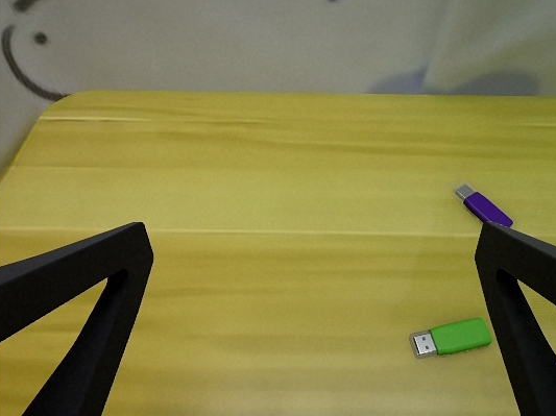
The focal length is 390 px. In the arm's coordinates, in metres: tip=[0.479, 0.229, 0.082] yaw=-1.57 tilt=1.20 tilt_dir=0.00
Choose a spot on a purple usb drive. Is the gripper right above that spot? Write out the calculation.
Purple usb drive: at (480, 206)
Where the gripper would land: (319, 373)
Error right in the image ~ 0.132 m
Error up in the image ~ 0.130 m
Image right, in the arm's axes = (cos(yaw), sin(yaw)) = (cos(-1.57), sin(-1.57)) = (0.001, -1.000)
Image up, in the arm's axes = (-sin(yaw), cos(yaw)) = (1.000, 0.001)
Move = error right * image right + error up * image up = 0.132 * (0.001, -1.000) + 0.130 * (1.000, 0.001) = (0.130, -0.132) m
Goal = tip + move = (0.479, 0.229) + (0.130, -0.132) = (0.609, 0.097) m
Length of the move = sqrt(0.130**2 + (-0.132)**2) = 0.185 m
Lined up (within 0.02 m)? 0.185 >= 0.02, so no
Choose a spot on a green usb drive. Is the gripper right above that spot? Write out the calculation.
Green usb drive: at (470, 335)
Where the gripper would land: (319, 373)
Error right in the image ~ 0.101 m
Error up in the image ~ 0.023 m
Image right, in the arm's axes = (cos(yaw), sin(yaw)) = (cos(-1.57), sin(-1.57)) = (0.001, -1.000)
Image up, in the arm's axes = (-sin(yaw), cos(yaw)) = (1.000, 0.001)
Move = error right * image right + error up * image up = 0.101 * (0.001, -1.000) + 0.023 * (1.000, 0.001) = (0.023, -0.101) m
Goal = tip + move = (0.479, 0.229) + (0.023, -0.101) = (0.502, 0.128) m
Length of the move = sqrt(0.023**2 + (-0.101)**2) = 0.104 m
Lined up (within 0.02 m)? 0.104 >= 0.02, so no
